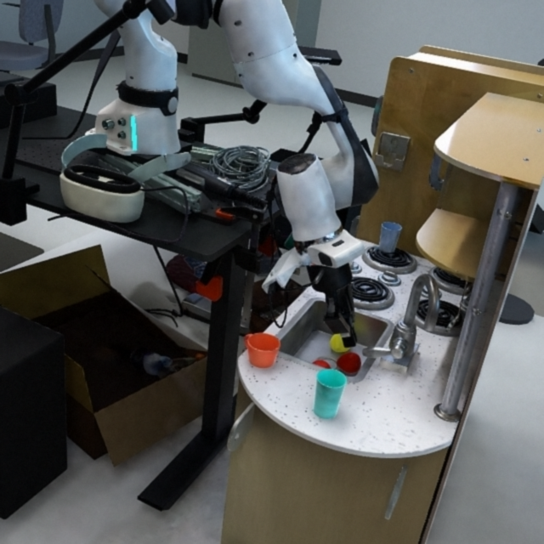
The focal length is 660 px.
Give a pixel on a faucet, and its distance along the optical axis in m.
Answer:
[410,316], 1.185 m

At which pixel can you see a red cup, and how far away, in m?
[263, 346], 1.190 m

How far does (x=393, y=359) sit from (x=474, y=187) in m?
0.351

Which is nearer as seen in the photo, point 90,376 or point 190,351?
point 90,376

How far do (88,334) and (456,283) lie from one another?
3.581 ft

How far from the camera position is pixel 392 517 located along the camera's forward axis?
3.969 feet

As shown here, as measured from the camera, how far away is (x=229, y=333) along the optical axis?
1611 millimetres

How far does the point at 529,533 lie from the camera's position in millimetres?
1647

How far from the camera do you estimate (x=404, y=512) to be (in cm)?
119.4

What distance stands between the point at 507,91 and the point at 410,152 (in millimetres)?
250

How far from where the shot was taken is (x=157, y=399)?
1745 millimetres

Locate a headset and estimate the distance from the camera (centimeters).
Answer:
(110, 196), 125.3 centimeters

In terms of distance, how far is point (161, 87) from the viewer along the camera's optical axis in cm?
143.0

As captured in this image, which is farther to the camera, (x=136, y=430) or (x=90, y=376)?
(x=90, y=376)

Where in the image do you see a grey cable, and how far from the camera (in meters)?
(256, 172), 1.524 meters

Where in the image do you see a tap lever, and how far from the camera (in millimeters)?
[399, 349], 1170 millimeters

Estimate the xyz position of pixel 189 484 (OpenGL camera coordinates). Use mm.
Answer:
(-204, -523, -1636)

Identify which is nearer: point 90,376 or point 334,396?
point 334,396

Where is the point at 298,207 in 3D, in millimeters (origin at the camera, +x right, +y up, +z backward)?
(44, 106, -1092)

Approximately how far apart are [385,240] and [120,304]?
95.0 cm

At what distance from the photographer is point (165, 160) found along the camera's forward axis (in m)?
1.266

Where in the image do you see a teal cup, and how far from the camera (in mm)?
(336,382), 1069 mm

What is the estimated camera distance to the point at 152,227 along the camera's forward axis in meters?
1.293
